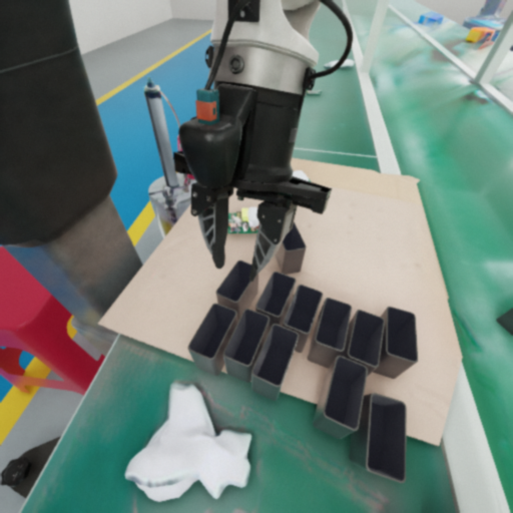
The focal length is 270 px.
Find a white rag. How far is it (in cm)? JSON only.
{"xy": [171, 474], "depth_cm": 20.9}
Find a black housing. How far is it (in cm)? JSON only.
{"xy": [382, 443], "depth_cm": 24.3}
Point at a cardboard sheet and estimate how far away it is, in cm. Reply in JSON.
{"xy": [344, 179], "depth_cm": 53.3}
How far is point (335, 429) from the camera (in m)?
0.226
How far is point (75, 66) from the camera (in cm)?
22.5
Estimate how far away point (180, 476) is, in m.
0.209
